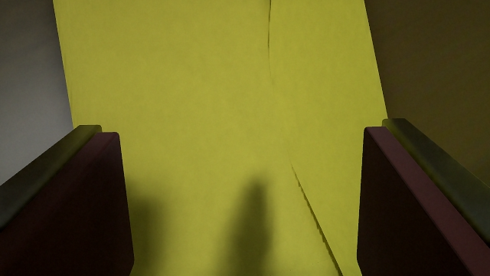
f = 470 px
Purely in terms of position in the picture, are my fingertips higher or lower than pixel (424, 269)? The fingertips are higher in the picture.
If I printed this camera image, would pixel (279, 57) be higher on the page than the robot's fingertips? Yes.
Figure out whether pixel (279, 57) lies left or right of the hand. Hmm, right.
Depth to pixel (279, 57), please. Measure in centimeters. 16.3 cm from the camera.
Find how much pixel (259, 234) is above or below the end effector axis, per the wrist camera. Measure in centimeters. Target offset 4.7 cm down.
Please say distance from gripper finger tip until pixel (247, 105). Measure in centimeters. The gap is 8.5 cm.
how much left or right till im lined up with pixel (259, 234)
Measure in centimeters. That's 0.4 cm to the right.
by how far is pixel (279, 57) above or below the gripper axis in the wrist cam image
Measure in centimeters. Target offset 0.6 cm up.
